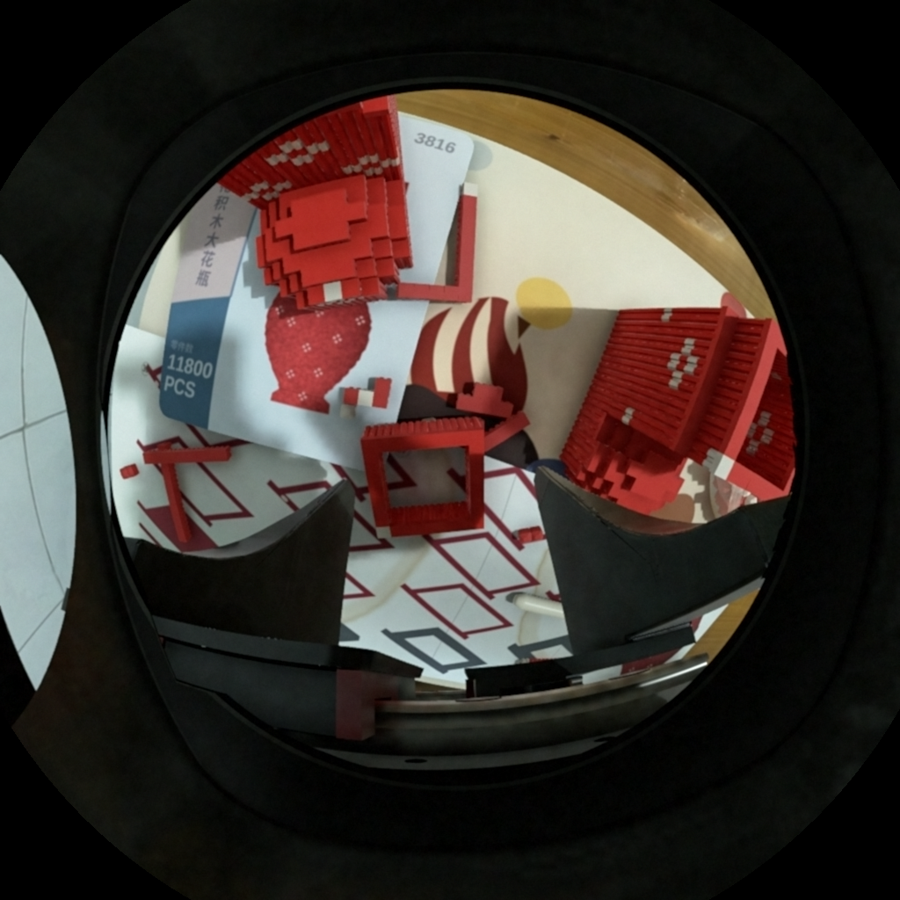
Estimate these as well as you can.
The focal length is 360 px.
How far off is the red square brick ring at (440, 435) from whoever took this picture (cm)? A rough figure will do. Close to 16 cm.
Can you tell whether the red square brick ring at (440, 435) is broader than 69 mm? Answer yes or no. No.
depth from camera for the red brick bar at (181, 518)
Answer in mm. Looks like 186 mm.
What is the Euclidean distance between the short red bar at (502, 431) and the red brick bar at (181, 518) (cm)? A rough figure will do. Around 21 cm.
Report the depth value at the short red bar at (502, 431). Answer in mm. Around 178 mm.
